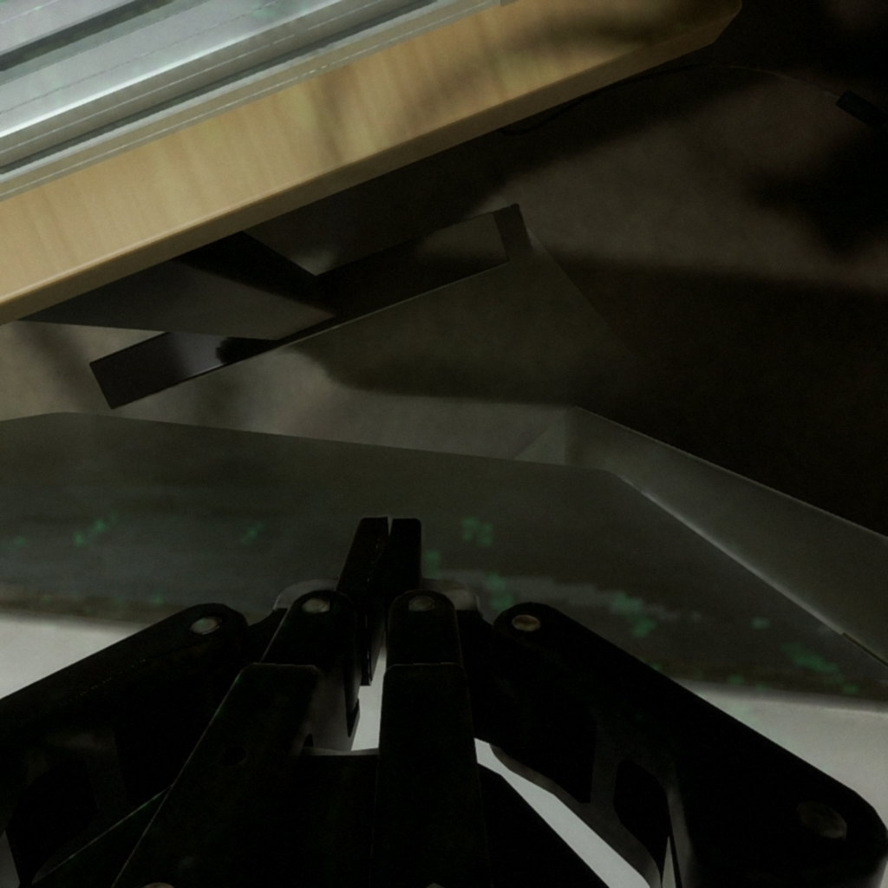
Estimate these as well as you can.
The lateral correction needed for pixel [594, 517] is to the right.
If you compare pixel [167, 607] and pixel [203, 569], the one nearest the gripper jaws is pixel [167, 607].
To be level with pixel [594, 517], the gripper must still advance 0.250 metres.
